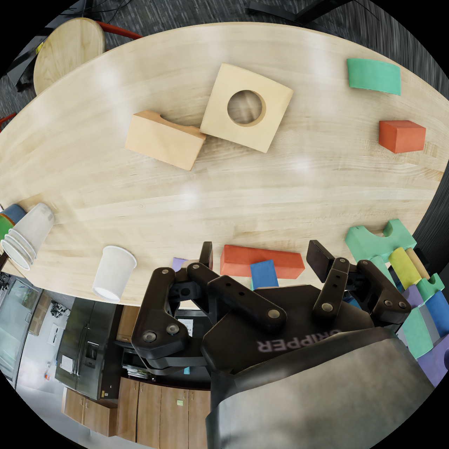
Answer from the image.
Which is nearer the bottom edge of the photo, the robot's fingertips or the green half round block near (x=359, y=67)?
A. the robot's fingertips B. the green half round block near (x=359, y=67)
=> A
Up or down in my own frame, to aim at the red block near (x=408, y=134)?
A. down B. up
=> B
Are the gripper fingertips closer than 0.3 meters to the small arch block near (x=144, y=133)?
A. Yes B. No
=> A
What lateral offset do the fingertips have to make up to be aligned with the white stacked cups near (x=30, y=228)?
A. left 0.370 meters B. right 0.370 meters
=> A
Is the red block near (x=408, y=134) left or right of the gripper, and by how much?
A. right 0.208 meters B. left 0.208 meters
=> A
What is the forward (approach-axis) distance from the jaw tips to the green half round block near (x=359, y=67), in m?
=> 0.008 meters.
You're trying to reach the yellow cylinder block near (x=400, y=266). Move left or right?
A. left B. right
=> B
